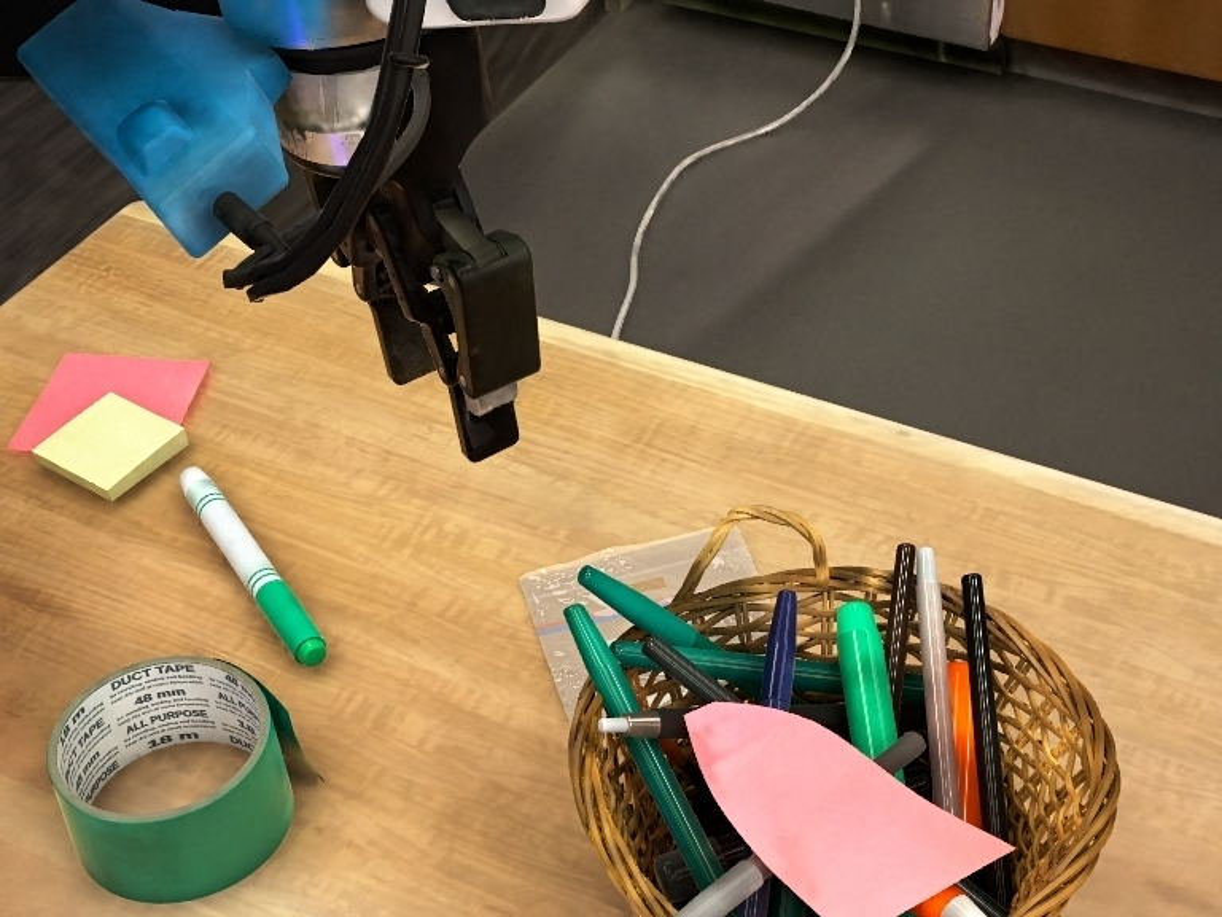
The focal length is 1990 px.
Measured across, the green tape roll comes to 0.09 m.
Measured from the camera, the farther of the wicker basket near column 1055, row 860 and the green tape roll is the green tape roll.
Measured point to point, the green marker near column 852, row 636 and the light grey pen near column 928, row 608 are 0.03 m apart.
